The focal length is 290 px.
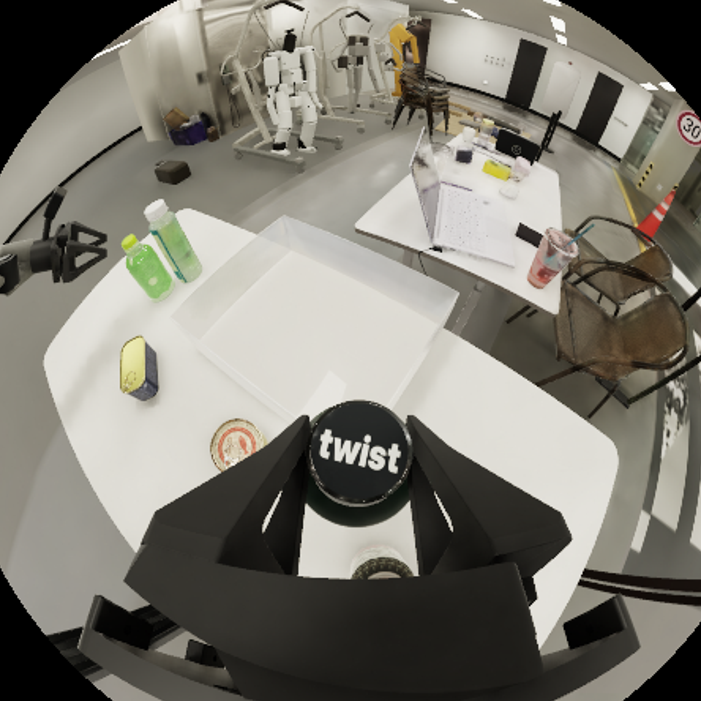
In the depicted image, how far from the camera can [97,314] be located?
1.634 feet

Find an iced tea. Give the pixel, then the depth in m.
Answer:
(559, 242), 0.516 m

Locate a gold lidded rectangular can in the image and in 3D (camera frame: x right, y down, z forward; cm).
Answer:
(142, 386), at (-32.1, 4.8, 36.1)

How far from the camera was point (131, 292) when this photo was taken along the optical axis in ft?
1.705

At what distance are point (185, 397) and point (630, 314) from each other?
5.270ft

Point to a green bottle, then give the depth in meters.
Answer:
[161,280], 0.466 meters

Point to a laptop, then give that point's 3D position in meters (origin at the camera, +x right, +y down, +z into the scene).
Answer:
[457, 215], at (0.312, -0.411, 0.758)

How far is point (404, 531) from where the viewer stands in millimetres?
303

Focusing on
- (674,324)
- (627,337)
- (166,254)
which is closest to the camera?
(166,254)

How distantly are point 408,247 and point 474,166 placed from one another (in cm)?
71.7

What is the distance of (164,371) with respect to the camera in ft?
1.378

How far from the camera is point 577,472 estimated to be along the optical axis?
1.046 ft

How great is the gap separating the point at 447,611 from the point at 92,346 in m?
0.726

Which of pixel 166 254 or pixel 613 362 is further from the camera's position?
pixel 613 362

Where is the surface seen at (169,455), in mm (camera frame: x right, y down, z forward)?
(-274, 151, 352)

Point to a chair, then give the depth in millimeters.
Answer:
(656, 327), 709 millimeters

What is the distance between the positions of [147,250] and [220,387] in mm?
296

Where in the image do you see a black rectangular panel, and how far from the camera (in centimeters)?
[529,152], 101.9 centimeters

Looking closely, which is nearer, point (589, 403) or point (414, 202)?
point (414, 202)

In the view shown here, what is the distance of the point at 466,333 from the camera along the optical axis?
4.488 feet

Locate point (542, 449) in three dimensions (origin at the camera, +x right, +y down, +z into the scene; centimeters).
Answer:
(28.6, 14.4, 34.3)

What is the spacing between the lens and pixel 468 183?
897mm

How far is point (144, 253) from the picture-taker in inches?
16.06
